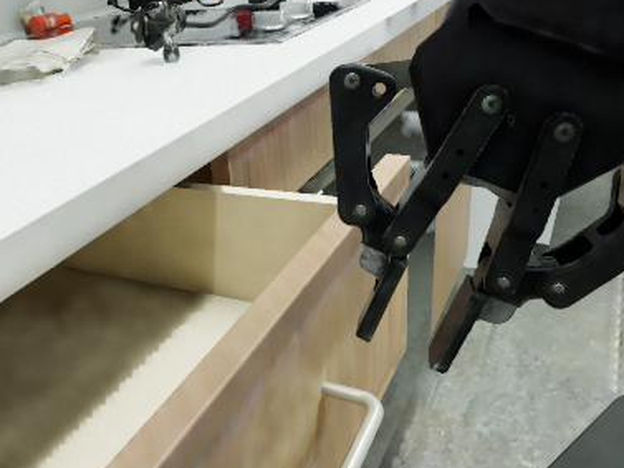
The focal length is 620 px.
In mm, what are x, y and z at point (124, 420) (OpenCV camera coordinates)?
(-128, 126, 394)

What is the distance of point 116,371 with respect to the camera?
1.451 ft

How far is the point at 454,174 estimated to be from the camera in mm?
224

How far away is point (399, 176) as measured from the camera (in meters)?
0.435

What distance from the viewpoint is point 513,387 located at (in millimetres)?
1478

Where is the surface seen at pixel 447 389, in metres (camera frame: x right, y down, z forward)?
(0.303, 0.369, 1.480)

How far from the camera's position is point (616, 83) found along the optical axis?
0.712 feet

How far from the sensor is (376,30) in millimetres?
769

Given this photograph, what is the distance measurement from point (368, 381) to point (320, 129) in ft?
1.141

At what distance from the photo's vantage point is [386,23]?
0.801 meters

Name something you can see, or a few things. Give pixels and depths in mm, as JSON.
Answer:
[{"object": "beige folded cloth", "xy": [5, 73], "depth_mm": 685}]

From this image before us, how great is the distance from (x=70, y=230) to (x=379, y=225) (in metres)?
0.182

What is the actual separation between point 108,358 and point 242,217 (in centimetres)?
15.1

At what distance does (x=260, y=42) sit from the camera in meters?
0.707
